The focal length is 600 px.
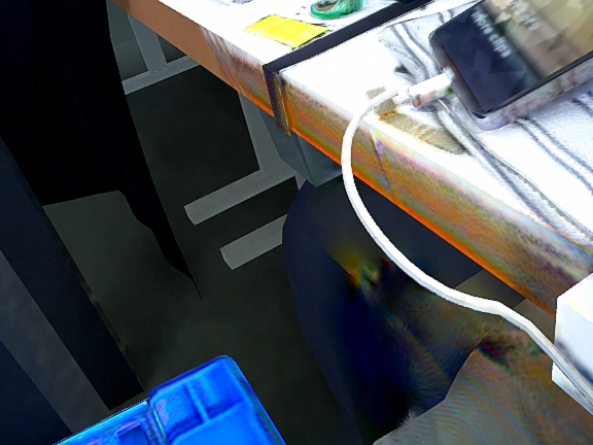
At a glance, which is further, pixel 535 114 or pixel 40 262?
pixel 40 262

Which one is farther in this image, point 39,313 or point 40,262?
point 40,262

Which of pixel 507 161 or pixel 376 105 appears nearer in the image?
pixel 507 161

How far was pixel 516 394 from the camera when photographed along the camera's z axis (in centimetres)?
37.3

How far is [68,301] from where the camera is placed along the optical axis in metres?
0.968

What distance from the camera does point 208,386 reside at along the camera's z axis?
0.889 feet

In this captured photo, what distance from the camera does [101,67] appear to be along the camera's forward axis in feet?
2.171

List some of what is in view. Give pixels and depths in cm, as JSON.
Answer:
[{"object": "green thread cone", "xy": [357, 5], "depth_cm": 37.3}, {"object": "yellow label", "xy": [300, 35], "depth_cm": 36.1}, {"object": "white charging cable", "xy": [508, 313], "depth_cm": 18.2}]

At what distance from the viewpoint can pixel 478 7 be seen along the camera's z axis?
0.907 feet

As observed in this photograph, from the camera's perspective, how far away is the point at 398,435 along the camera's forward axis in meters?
0.491

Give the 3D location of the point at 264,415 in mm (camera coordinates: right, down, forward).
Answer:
(-14, 82, 257)

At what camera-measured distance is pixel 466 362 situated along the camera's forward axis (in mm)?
424

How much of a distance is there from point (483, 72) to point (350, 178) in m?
0.076

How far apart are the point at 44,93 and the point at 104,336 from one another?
0.409m

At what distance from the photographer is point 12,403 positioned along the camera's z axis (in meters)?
0.312

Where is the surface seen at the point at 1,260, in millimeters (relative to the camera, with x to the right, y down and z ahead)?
(-194, 25, 403)

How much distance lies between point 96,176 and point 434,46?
2.830 ft

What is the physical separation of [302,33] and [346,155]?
0.147 metres
